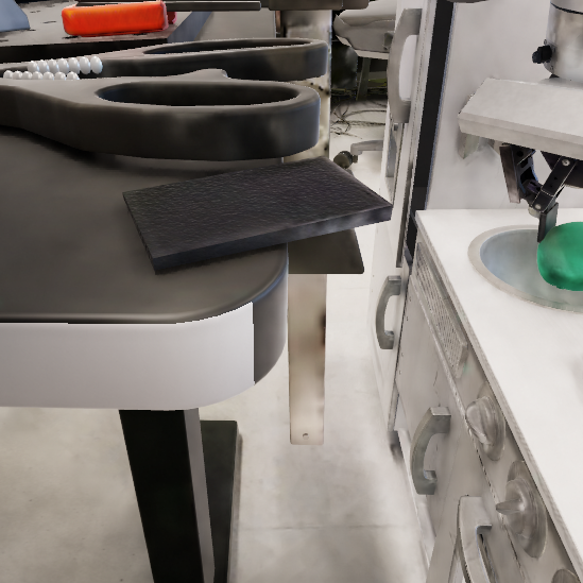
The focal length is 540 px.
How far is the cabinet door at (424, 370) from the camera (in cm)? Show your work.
True size ≈ 25.7 cm
Edge pixels: (409, 276), (445, 495)
Apparent size = √((445 − 409)² + (495 − 276)²) = 222 px
Depth = focal length × true size ÷ apparent size = 540 × 25.7 ÷ 222 = 62.5 cm
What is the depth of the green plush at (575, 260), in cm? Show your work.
True size ≈ 6.4 cm
Edge pixels: (575, 221), (575, 290)
Apparent size = 290 − 221 = 69 px
Depth = focal length × true size ÷ apparent size = 540 × 6.4 ÷ 69 = 50.1 cm
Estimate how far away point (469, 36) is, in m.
0.551
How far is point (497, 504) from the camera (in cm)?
36.8
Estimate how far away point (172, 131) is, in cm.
10.4
